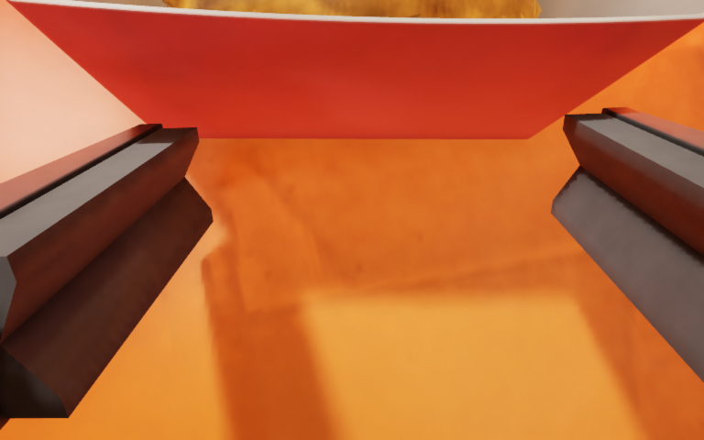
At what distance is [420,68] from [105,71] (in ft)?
0.19

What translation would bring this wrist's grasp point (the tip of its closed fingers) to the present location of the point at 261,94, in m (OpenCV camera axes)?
(-0.025, -0.011, -0.010)

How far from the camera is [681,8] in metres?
0.08

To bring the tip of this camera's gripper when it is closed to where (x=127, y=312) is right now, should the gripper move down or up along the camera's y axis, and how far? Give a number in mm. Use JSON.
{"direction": "down", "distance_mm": 28}

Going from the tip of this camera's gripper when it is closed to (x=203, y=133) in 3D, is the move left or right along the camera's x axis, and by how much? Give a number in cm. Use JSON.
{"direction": "left", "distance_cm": 4.4}

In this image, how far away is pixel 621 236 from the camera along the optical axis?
0.08 metres

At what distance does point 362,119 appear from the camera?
113 millimetres

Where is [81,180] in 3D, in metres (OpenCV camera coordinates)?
(-0.038, -0.006, 0.067)

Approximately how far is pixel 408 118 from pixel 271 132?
0.114 ft

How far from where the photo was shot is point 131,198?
71 mm

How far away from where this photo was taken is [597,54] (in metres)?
0.09

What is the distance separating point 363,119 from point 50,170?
0.07 meters

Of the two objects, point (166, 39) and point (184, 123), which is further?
point (184, 123)

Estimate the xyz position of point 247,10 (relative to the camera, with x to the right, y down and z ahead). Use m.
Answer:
(-0.023, -0.046, 0.104)

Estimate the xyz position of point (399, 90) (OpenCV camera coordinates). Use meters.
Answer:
(0.010, -0.027, 0.097)

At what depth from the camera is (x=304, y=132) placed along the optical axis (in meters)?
0.12

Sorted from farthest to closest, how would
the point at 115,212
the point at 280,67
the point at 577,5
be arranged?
the point at 577,5 > the point at 280,67 > the point at 115,212

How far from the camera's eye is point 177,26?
74 millimetres

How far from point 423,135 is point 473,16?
1.22 inches

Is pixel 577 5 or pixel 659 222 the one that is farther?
pixel 577 5

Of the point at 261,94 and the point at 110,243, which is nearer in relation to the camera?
the point at 110,243

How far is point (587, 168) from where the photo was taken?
92 mm

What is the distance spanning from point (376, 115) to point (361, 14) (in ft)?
0.07

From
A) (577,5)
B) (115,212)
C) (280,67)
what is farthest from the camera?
(577,5)

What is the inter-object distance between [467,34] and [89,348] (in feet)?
0.24

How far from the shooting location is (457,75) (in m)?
0.09

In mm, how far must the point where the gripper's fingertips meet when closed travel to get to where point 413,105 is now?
14
